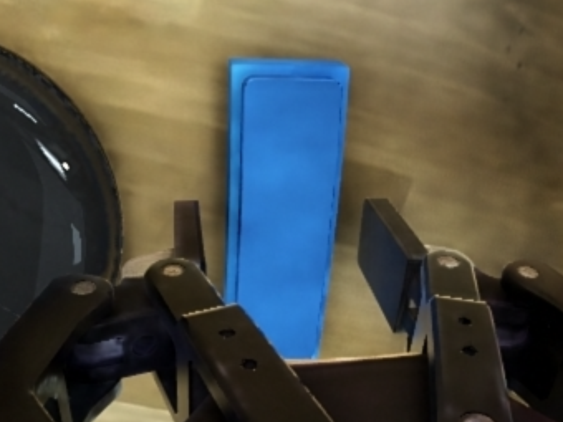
Camera distance of the blue block located at 267,268, in centimetres? A rough figure will do. Digits only.
17
Estimate how far from the lens point 240,378 is. I need it in centimetres. A rough figure will do. Digits only.
9
I'm checking: point 550,280 further than 20cm from the camera?
no
